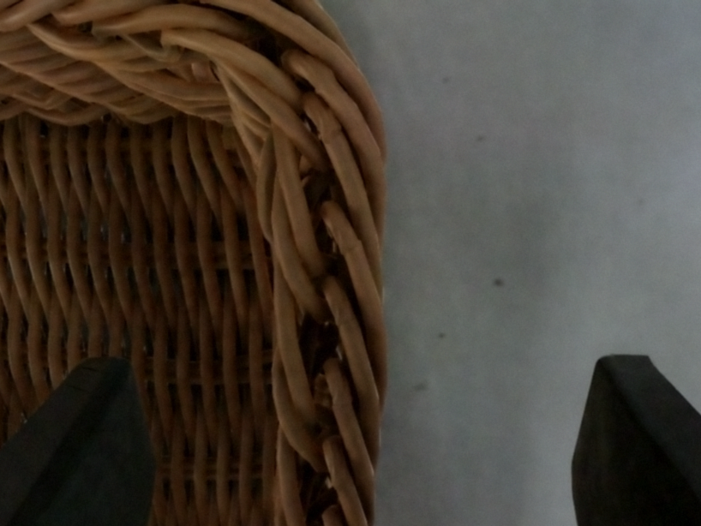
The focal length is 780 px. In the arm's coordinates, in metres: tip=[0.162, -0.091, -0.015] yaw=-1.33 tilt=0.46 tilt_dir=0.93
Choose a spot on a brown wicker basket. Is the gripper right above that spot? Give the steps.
Brown wicker basket: at (174, 76)
Spot straight below the gripper: (459, 289)
Error right in the picture ≈ -0.047 m
Error up in the picture ≈ 0.043 m
Picture right, in the arm's axes = (cos(yaw), sin(yaw)) = (cos(-1.33), sin(-1.33)) = (0.238, -0.971)
Picture up, in the arm's axes = (-sin(yaw), cos(yaw)) = (0.971, 0.238)
Move = error right × picture right + error up × picture up = -0.047 × (0.238, -0.971) + 0.043 × (0.971, 0.238) = (0.031, 0.056) m
Target = tip + move = (0.162, -0.091) + (0.031, 0.056) = (0.193, -0.035) m
Length of the move = √(0.031² + 0.056²) = 0.064 m
Lined up (within 0.02 m)? 0.064 ≥ 0.02, so no
